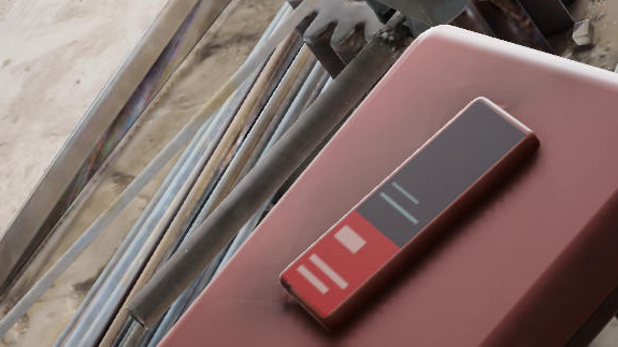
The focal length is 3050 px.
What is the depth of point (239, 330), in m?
1.914
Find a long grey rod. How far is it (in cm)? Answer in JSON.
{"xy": [68, 260], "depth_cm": 273.5}
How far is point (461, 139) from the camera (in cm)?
191.0
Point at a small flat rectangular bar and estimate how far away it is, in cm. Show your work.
Location: (357, 265)
Opposite edges: (302, 307), (513, 117)
Size in the image = sqrt((513 - 302)**2 + (307 - 117)**2) = 284 px
Physical size ~ 17.6 cm
Distance = focal length * physical size / size in the image = 3050 * 17.6 / 284 = 189.0 cm
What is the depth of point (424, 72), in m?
2.001
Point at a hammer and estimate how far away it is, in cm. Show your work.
Location: (277, 160)
Opposite edges: (134, 319), (403, 27)
Size in the image = sqrt((403 - 134)**2 + (319 - 27)**2) = 397 px
Physical size ~ 33.3 cm
Distance = focal length * physical size / size in the image = 3050 * 33.3 / 397 = 255.8 cm
